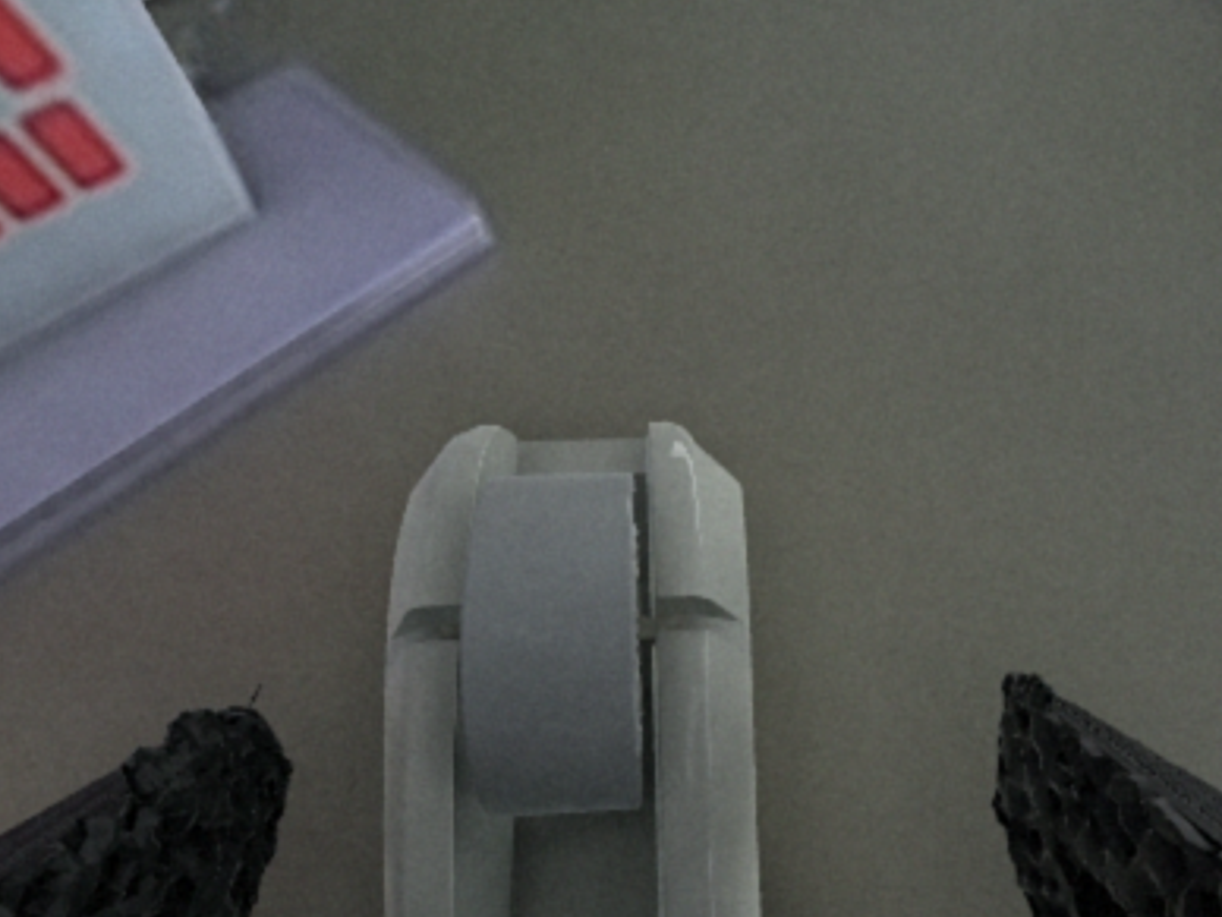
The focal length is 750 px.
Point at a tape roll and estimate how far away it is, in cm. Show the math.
Position in the image: (571, 745)
Endpoints: (544, 476), (554, 812)
Span in pixels = sqrt((554 - 544)^2 + (812 - 476)^2) = 336 px
Actual span: about 3.9 cm
Depth = focal length * actual span / span in pixels = 750 * 3.9 / 336 = 8.7 cm
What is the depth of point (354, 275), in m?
0.174
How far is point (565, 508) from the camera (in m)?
0.087
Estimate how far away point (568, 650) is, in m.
0.079
